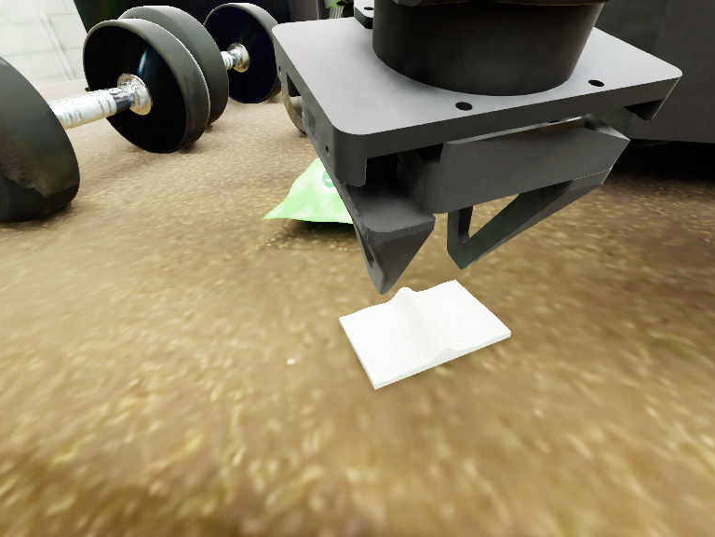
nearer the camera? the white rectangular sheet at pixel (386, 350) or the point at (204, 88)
white rectangular sheet at pixel (386, 350)
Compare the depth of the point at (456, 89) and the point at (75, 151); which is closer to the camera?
point at (456, 89)
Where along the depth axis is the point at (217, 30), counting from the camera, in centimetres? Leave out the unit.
69.6
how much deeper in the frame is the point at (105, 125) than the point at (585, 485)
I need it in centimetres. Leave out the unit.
55.8
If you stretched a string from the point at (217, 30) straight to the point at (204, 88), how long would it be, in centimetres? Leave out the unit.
31.4
